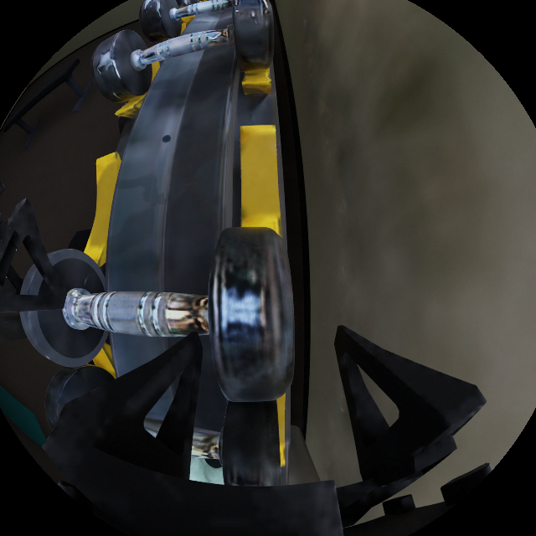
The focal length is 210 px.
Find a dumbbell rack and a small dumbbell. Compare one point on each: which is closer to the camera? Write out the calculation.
Dumbbell rack: at (260, 190), depth ≈ 20.1 cm
Small dumbbell: at (263, 333), depth ≈ 7.7 cm
Compare the depths: 7.7 < 20.1
Answer: small dumbbell
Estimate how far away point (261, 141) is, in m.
0.191
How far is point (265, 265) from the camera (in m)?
0.086
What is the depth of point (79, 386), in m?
0.117
